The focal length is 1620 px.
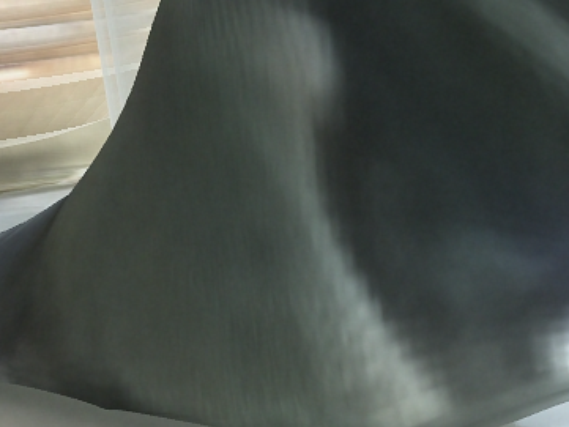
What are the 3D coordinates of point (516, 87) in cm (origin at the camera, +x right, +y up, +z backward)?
(2.6, 1.4, -18.1)

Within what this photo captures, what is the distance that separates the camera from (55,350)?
21.3 centimetres

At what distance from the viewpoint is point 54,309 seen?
0.213 meters

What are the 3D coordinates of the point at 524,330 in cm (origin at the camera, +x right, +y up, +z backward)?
(2.8, -1.4, -18.7)

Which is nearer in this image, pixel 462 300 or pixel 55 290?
pixel 462 300

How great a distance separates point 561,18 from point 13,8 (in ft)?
0.606

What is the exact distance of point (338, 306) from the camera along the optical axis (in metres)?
0.187

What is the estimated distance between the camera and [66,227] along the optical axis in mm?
215

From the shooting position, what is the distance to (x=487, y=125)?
0.181m

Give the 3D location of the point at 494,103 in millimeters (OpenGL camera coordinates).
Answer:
(23, 12, -180)

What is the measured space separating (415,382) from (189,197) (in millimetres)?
34

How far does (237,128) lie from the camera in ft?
0.601

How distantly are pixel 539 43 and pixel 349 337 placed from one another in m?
0.040

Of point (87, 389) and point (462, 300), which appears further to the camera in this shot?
point (87, 389)

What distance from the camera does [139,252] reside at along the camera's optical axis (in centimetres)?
19.9

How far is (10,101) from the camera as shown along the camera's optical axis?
0.368m

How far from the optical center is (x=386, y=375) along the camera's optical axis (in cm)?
19.0

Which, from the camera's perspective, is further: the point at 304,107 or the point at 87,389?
the point at 87,389

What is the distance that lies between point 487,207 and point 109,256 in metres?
0.050

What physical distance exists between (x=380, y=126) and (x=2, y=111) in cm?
20.5
